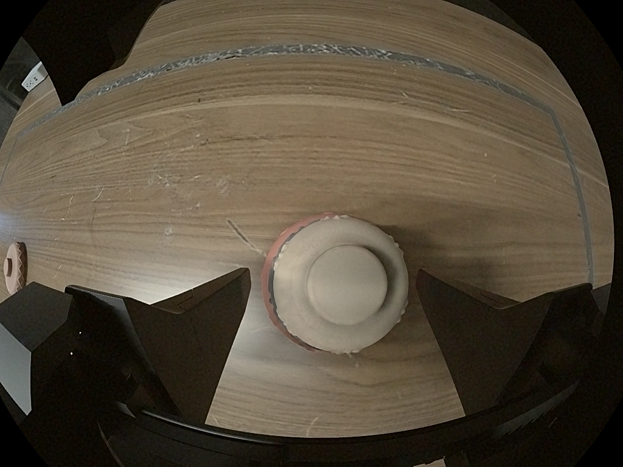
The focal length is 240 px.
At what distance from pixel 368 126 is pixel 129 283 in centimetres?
23.0

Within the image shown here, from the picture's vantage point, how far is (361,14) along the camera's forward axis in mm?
219

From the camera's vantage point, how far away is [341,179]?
0.17 metres

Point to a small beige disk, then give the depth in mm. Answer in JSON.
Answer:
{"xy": [348, 267], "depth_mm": 74}

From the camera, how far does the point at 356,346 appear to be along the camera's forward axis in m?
0.08

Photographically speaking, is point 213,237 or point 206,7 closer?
point 213,237

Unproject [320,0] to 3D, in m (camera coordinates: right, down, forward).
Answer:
(0.013, -0.332, 0.230)

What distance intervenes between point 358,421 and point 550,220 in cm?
25.3

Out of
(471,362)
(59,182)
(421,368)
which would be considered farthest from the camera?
(59,182)

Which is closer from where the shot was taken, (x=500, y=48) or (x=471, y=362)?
(x=471, y=362)

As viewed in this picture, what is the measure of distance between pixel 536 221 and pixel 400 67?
0.20 metres

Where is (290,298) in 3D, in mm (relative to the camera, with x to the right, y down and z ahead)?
(-7, 22, 81)

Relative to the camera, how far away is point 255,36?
20.9 centimetres

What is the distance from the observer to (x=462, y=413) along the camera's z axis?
0.13m

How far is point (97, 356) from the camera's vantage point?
3.6 cm

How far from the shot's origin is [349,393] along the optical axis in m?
0.14

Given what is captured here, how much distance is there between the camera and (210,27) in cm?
22.1

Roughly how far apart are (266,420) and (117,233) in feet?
0.62
